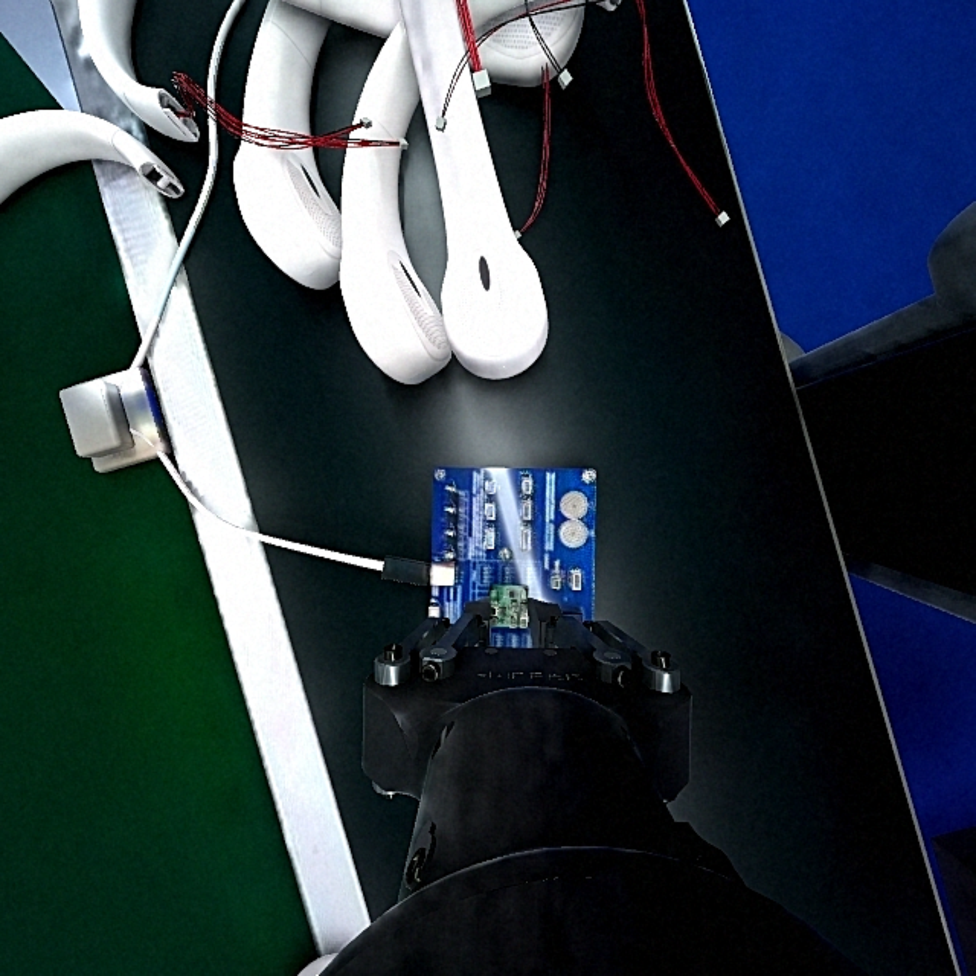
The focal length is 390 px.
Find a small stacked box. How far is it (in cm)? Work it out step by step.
Pixel: (101, 438)
Endpoints: (102, 376), (128, 465)
Apparent span = sqrt((128 - 102)**2 + (465 - 376)**2) = 93 px
Actual span ~ 6.0 cm
Distance = focal length * actual span / apparent span = 390 * 6.0 / 93 = 25.2 cm
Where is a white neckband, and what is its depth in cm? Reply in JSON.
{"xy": [403, 314], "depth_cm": 19.4}
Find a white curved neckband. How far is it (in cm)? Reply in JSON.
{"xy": [484, 247], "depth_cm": 22.8}
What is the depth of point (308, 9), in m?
0.228
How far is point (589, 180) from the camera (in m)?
0.256
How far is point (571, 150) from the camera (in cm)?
25.6
